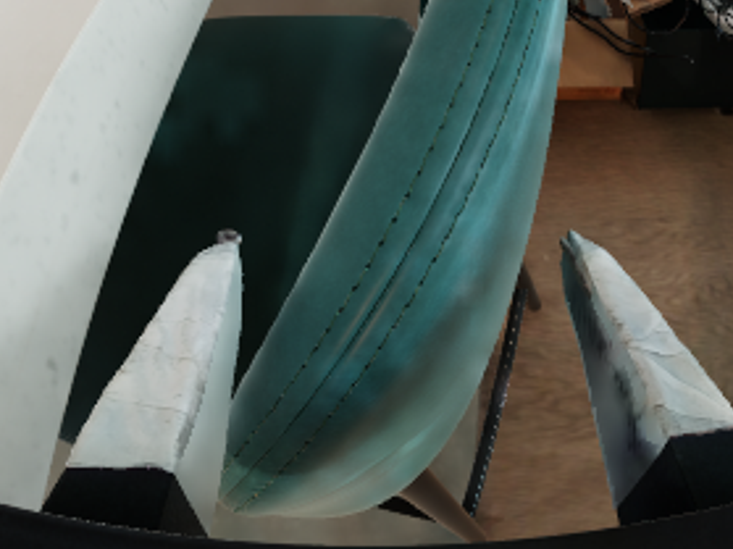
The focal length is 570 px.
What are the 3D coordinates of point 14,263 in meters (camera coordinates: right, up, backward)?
(-0.077, 0.001, -0.109)

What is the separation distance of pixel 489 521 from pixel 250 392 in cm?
80.7

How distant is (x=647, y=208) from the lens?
959mm

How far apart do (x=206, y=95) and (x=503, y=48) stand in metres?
0.393

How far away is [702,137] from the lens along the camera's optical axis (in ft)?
3.230

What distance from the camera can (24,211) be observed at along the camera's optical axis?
0.111 m

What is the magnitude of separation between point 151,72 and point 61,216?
57mm

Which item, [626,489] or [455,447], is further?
[455,447]

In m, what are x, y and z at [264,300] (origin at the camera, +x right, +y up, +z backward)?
(-0.062, -0.016, -0.343)

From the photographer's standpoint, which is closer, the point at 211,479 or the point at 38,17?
the point at 211,479

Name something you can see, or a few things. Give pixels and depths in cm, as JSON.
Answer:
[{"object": "black crate", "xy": [697, 56], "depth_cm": 89.5}]

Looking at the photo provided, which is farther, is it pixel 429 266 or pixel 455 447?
pixel 455 447

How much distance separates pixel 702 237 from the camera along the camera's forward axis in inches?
35.62

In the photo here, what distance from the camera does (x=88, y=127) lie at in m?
0.130

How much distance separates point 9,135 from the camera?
112 millimetres

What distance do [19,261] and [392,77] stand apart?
1.106 feet

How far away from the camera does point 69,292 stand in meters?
0.126

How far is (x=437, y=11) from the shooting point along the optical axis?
0.109 metres
